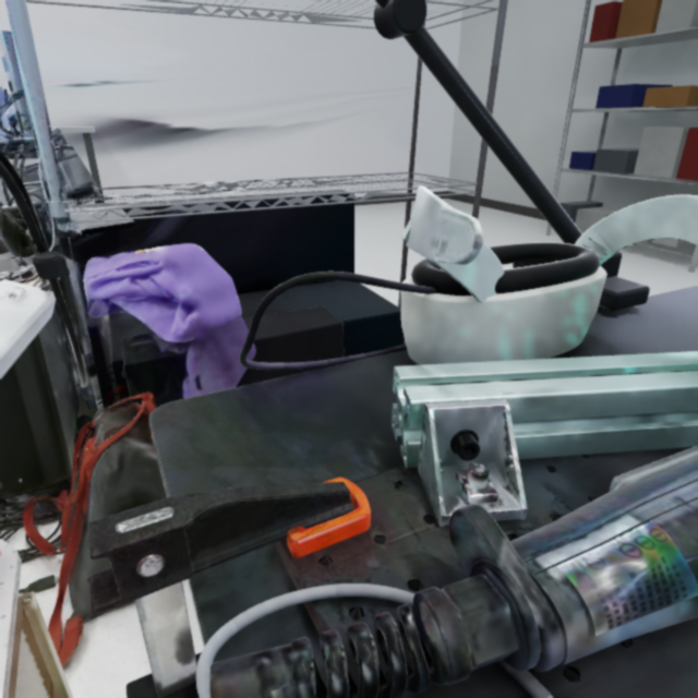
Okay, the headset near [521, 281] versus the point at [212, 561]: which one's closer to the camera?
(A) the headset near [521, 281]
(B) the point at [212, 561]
(B)

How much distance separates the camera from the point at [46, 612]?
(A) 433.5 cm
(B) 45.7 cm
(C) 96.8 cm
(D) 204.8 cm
(C)

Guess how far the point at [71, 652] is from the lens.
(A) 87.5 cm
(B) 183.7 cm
(A)

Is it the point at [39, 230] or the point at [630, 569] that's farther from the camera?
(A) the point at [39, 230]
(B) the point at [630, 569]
(A)

